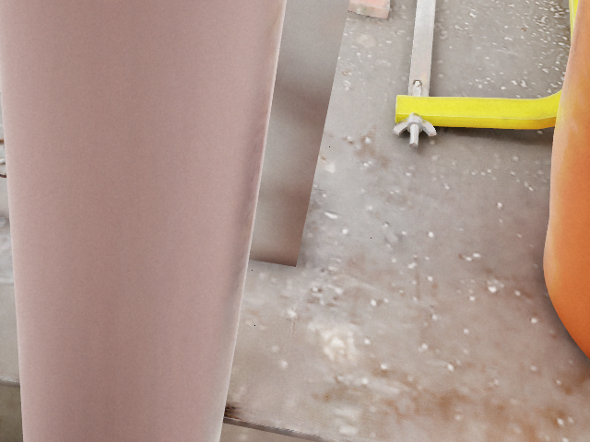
From where the picture was taken, the yellow hacksaw located at 418,100 is about 680 millimetres away.
Of the pair the spot at pixel 346,191 and the spot at pixel 102,98, the one farther out is the spot at pixel 346,191.
A string stretched from the yellow hacksaw located at 418,100 to the spot at pixel 459,281 would measure 135 millimetres.
Depth comparison of the spot at pixel 447,92 and the spot at pixel 333,242: the farther is the spot at pixel 447,92.
